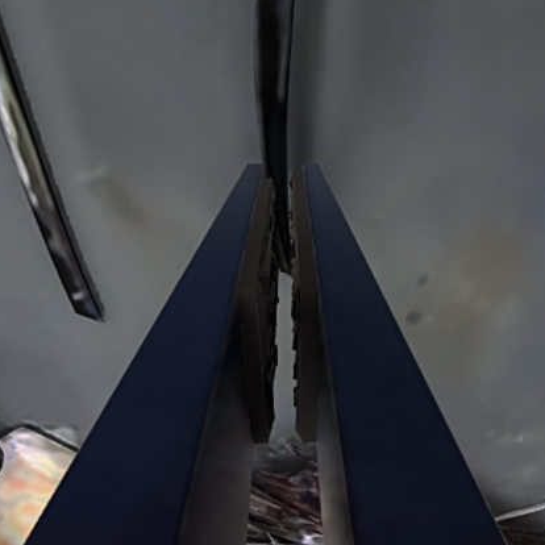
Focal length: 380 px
What margin of depth does the spot at pixel (x=237, y=202) have over the spot at pixel (x=157, y=510)? A rough figure will do.
Answer: 0.04 metres farther.
Distance of the spot at pixel (x=379, y=462) from the lens? A rough figure will do.
Answer: Depth: 0.02 metres.
The spot at pixel (x=237, y=285) — depth? A rough figure will do.
Answer: Looks like 0.04 metres.
Depth reading at the spot at pixel (x=514, y=535)? A rough figure will do.
Answer: The depth is 0.18 metres.
